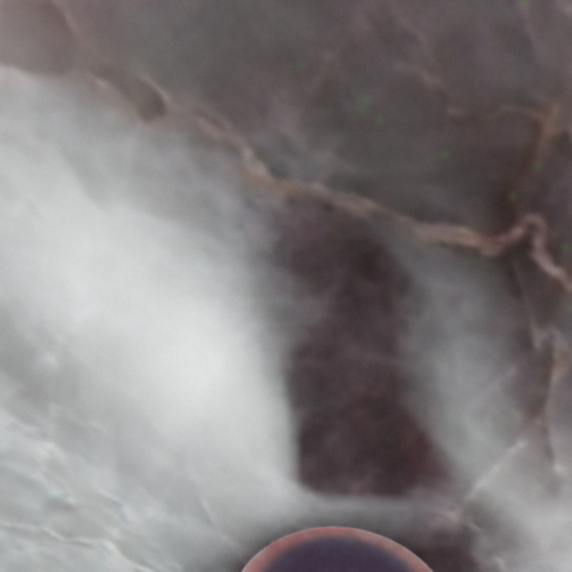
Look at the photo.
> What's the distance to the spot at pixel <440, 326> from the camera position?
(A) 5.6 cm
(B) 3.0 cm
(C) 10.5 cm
C
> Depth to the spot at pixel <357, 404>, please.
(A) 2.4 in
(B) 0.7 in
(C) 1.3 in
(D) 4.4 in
D
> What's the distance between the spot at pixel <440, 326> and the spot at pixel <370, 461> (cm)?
2.8 cm
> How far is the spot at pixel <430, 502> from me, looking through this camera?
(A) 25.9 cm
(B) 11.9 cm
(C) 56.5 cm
B
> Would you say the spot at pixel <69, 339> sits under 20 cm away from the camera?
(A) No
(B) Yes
B
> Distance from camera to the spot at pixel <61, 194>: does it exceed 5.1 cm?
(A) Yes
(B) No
A
